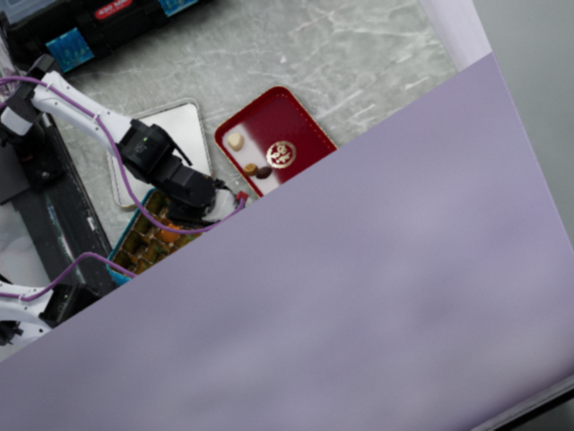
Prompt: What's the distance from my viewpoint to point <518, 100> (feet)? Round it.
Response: About 18 feet.

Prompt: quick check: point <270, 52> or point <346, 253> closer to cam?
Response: Point <346, 253>.

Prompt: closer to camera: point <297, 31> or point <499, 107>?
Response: Point <499, 107>.

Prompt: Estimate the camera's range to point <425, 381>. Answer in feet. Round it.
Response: About 14 feet.

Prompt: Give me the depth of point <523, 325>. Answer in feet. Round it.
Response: About 14 feet.

